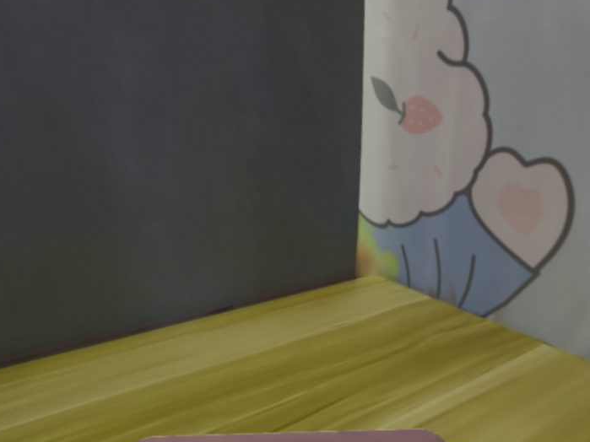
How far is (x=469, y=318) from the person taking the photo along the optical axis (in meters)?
0.418

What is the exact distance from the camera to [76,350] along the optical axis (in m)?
0.381

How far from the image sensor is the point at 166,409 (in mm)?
293

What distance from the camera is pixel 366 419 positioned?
0.902 feet

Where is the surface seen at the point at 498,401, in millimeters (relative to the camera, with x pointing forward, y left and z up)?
(289, -149, -133)

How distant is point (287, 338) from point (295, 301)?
8.9 centimetres

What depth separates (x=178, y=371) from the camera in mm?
340

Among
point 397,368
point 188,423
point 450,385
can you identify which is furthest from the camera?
point 397,368

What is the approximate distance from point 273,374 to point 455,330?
190 millimetres

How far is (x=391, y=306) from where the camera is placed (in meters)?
0.453

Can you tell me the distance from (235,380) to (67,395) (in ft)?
0.426

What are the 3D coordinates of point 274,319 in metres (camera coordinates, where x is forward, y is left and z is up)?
(0.431, 0.022, -0.108)

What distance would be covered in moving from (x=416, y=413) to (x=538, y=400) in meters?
0.094

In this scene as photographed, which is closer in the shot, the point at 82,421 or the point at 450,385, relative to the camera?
the point at 82,421

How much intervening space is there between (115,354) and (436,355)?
29.4 centimetres

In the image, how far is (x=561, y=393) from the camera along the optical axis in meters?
0.294

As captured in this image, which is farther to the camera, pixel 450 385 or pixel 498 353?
pixel 498 353

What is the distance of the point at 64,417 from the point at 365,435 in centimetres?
28.1

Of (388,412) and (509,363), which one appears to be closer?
(388,412)

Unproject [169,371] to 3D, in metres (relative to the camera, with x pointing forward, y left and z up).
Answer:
(0.341, 0.107, -0.130)

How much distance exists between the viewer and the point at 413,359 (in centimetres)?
34.5

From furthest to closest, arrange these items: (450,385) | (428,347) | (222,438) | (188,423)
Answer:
(428,347) > (450,385) > (188,423) > (222,438)

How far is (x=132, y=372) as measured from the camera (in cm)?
34.1
